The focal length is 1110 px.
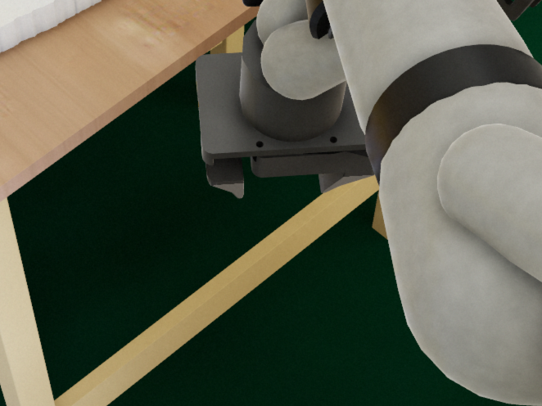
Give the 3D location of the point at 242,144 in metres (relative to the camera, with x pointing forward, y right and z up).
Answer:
(0.597, -0.015, 0.031)

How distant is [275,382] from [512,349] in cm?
128.9

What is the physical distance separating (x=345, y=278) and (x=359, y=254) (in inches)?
1.94

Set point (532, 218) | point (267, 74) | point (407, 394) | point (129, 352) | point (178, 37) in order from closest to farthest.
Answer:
point (532, 218)
point (267, 74)
point (178, 37)
point (129, 352)
point (407, 394)

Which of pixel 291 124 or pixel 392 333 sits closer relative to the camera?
pixel 291 124

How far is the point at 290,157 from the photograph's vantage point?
1.989ft

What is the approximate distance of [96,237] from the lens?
5.591ft

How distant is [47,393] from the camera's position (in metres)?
1.206

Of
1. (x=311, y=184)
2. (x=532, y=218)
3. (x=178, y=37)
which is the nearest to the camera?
(x=532, y=218)

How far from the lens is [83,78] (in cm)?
89.7

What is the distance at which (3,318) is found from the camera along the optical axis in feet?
3.457

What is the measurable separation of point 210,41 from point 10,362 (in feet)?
1.322

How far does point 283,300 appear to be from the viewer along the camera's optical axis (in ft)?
5.405

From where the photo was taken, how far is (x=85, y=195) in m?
1.755

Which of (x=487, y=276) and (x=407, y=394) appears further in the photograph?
(x=407, y=394)

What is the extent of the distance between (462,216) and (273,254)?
3.800 ft

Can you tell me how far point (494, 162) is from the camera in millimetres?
287

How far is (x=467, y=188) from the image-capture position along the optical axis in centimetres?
29.1

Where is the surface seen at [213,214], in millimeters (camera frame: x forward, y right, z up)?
(1741, -90, -17)

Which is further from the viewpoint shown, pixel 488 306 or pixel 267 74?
pixel 267 74

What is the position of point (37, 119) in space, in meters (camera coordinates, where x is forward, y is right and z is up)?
(0.867, -0.184, 0.066)

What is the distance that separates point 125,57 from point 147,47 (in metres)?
0.021

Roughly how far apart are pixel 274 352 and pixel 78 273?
0.320 metres
